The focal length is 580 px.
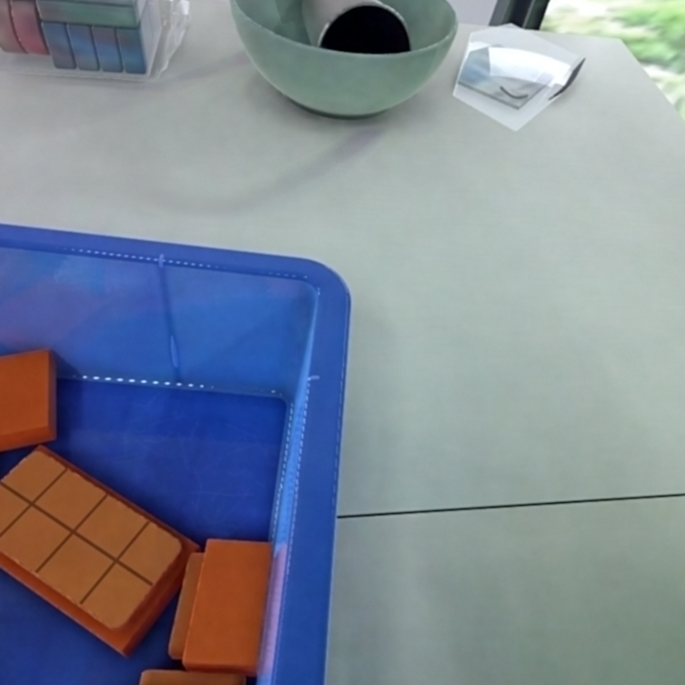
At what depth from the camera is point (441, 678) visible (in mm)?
179

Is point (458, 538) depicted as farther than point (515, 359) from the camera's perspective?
No

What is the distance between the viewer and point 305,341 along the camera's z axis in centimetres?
20.2

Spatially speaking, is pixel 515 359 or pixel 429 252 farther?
pixel 429 252

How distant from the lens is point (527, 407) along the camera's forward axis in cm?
24.0

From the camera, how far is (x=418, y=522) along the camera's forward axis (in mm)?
207

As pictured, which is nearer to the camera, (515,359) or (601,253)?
(515,359)

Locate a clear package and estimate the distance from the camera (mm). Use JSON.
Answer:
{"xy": [35, 4], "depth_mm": 324}

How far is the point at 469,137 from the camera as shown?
0.363m

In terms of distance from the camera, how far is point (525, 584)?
19.6 centimetres

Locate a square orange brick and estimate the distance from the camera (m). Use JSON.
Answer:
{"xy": [0, 418], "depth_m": 0.198}

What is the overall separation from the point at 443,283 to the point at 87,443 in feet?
0.546

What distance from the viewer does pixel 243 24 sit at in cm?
31.5

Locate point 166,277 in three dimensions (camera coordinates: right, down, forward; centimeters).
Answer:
(-5.6, -2.1, 19.0)

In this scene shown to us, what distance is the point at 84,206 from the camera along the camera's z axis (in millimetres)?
291

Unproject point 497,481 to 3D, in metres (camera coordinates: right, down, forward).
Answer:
(0.058, 0.052, 0.218)

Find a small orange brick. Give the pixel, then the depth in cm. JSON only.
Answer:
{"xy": [215, 591], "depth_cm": 17.0}

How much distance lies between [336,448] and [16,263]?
0.119 meters

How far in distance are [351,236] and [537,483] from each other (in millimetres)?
149

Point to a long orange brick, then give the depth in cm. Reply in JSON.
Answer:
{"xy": [55, 514], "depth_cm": 18.1}

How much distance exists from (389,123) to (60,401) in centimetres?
25.4
